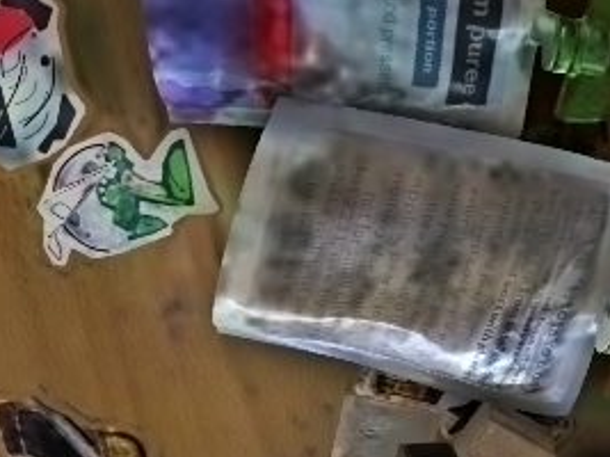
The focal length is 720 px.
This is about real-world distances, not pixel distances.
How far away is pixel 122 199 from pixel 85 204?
1.3cm

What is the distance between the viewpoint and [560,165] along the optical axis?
17.8 cm

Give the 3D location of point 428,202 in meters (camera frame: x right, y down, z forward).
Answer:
(0.030, -0.006, 0.175)

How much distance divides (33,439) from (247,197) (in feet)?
0.491

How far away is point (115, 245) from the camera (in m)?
0.222

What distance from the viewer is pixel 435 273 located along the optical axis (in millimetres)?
180

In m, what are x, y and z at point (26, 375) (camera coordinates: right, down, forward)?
(-0.102, 0.054, 0.245)

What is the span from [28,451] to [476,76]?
212 mm

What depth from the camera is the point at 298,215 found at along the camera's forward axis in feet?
0.571

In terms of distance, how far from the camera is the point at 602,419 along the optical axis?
0.673 ft

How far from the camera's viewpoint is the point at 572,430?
8.19 inches

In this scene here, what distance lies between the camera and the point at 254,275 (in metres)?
0.178

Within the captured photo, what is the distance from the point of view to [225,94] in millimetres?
179

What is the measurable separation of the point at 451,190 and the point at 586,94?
0.142 ft
